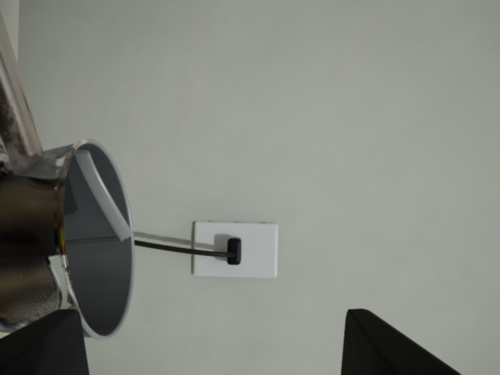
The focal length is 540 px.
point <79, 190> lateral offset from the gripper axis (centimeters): 13 to the left
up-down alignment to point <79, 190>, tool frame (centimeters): 12 down
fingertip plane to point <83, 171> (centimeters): 28
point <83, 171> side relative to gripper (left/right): left
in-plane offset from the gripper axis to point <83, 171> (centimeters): 11 to the left; 9 down
